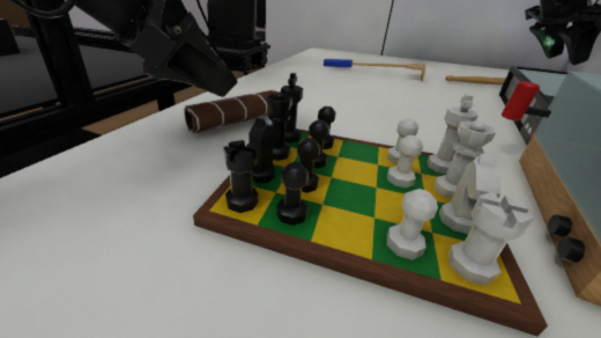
Out of the white pawn at pixel <400, 176> and the tube at pixel <257, 105>, which one is the farther away?
the tube

Depth ordering question: the spot at pixel <598, 298> in front of the spot at pixel <50, 154> relative to the camera?
yep

What depth would a depth sensor at the camera report for the white rook at pixel <482, 239>? In cm, please.
approx. 15.1 centimeters

